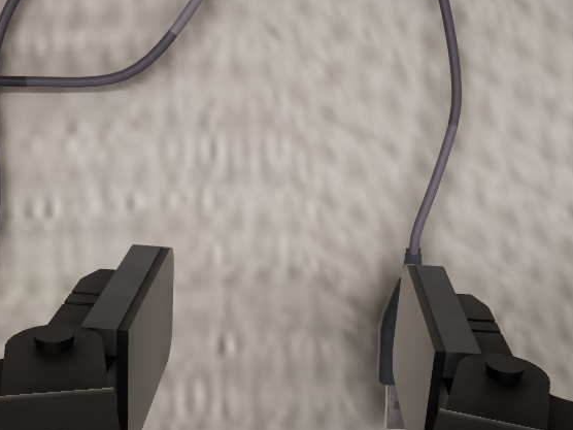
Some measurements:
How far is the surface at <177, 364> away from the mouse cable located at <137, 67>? Measured in 3D, the distance from the surface at <177, 364> to the mouse cable located at <137, 67> is 80 millimetres.
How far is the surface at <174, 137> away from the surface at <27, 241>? Measured in 3D, the distance from the surface at <174, 137> to the surface at <27, 241> is 48 millimetres.
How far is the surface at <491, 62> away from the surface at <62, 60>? Measured in 3D, the distance from the surface at <491, 62> to the surface at <62, 60> is 115 millimetres.
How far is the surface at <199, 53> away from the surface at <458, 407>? Measured in 3D, the distance from the surface at <199, 53> to the surface at <458, 407> is 153 millimetres.
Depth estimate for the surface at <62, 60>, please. The camera sees the surface at <62, 60> at a depth of 232 millimetres.
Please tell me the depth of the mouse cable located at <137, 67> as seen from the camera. The mouse cable located at <137, 67> lies at roughly 225 millimetres from the camera.
